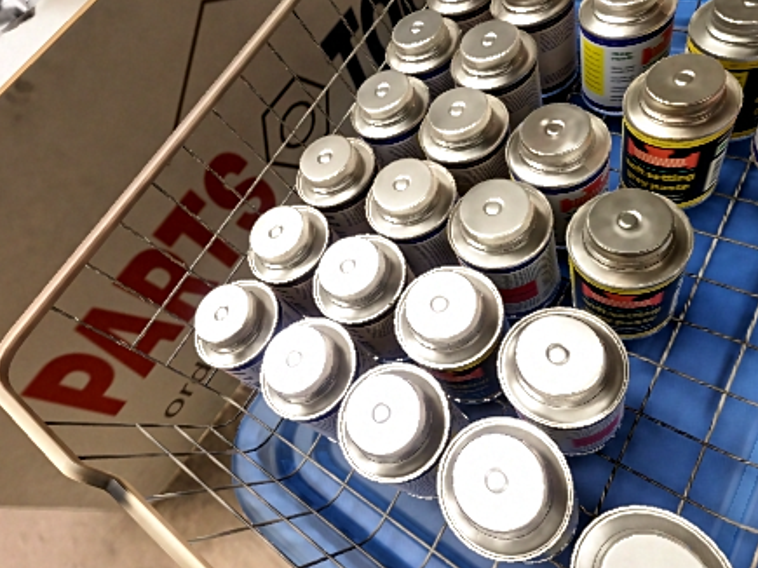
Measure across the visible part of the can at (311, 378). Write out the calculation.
Real size ≈ 6.5 cm
Edge pixels: (290, 419), (340, 325)
Size in pixels = √((340 - 290)² + (419 - 325)²) = 106 px
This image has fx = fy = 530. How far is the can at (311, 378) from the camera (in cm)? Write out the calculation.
Depth = focal length × real size / size in pixels = 530 × 6.5 / 106 = 32.5 cm
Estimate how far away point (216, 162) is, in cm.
96.1
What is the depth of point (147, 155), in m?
0.844
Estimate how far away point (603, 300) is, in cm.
31.5
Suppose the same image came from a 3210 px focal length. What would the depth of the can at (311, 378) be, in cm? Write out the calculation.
Depth = focal length × real size / size in pixels = 3210 × 6.5 / 106 = 196.8 cm
